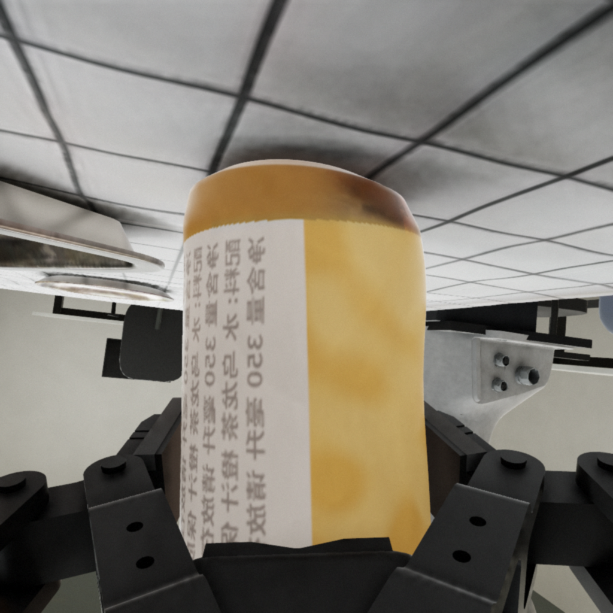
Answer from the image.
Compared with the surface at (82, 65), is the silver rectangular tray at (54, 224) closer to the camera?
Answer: nope
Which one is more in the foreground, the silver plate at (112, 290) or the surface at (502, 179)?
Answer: the surface at (502, 179)
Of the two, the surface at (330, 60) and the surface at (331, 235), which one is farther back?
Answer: the surface at (331, 235)
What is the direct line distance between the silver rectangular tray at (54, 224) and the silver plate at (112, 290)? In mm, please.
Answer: 436 mm
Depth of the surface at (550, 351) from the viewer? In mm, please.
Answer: 646 mm
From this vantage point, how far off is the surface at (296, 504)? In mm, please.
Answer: 97 mm
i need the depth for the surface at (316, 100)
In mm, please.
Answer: 91 mm
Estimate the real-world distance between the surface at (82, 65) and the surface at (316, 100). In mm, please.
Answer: 42 mm
